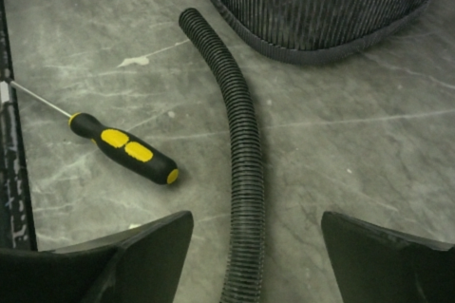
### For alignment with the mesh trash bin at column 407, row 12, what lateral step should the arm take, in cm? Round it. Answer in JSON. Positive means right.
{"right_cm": 16}

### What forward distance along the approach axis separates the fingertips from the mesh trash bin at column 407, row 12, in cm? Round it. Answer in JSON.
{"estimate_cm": 21}

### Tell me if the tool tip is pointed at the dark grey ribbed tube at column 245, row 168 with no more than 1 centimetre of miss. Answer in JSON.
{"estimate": false}

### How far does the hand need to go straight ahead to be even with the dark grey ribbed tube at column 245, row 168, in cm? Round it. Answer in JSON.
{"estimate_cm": 6}

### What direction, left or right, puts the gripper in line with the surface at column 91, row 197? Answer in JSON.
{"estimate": "left"}

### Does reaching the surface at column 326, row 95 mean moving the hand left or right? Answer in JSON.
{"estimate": "right"}

